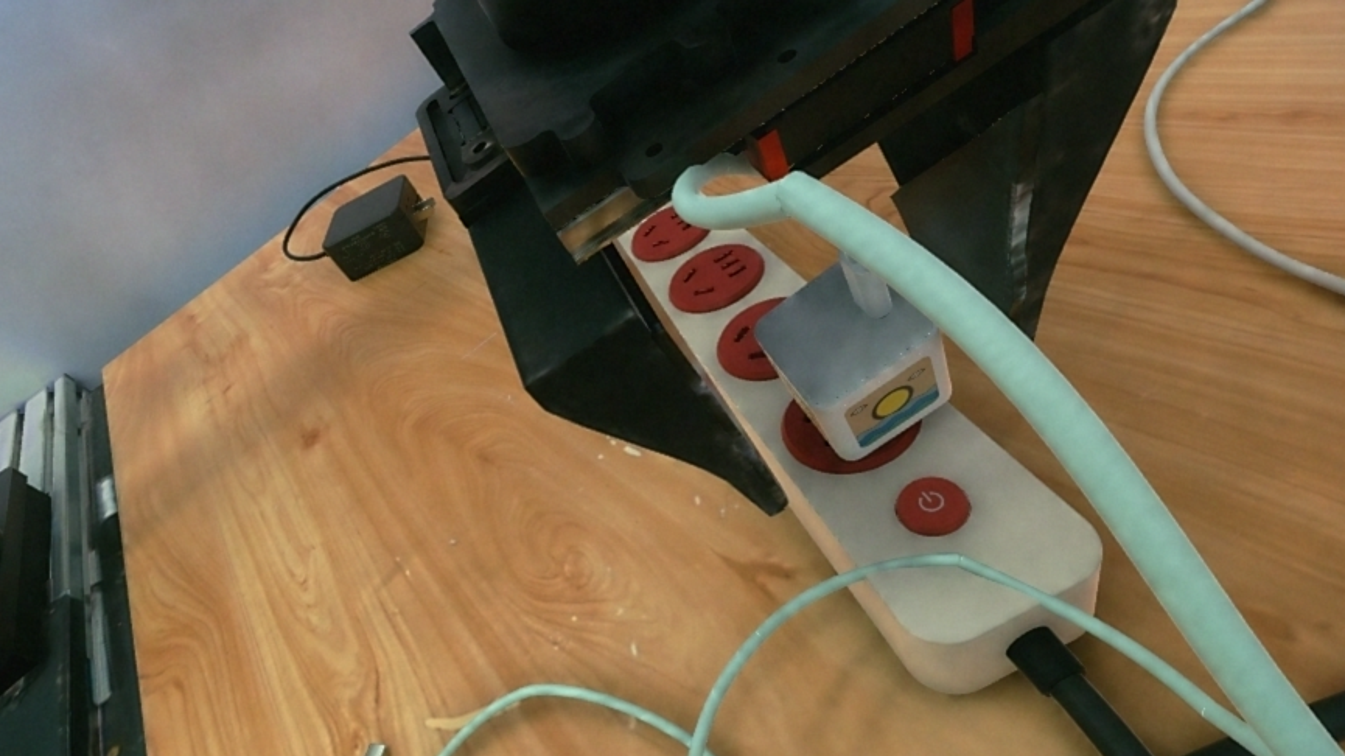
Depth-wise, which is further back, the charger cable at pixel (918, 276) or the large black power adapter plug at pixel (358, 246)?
The farther one is the large black power adapter plug.
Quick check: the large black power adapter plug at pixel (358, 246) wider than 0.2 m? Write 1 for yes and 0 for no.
0
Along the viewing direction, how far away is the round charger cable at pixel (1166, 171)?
Estimated at 0.228 m.
